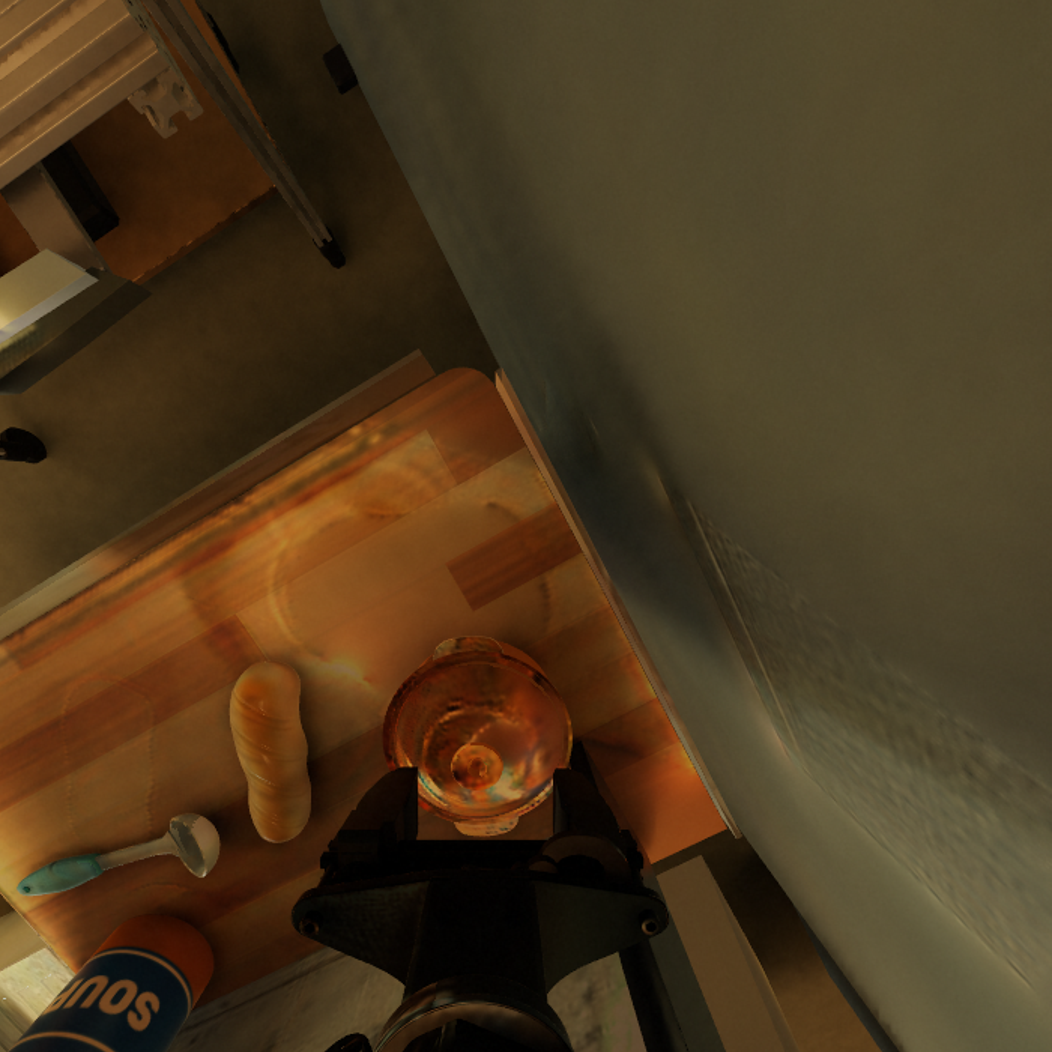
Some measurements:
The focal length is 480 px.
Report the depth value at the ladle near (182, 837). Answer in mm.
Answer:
271
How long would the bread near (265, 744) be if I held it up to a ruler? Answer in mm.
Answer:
95
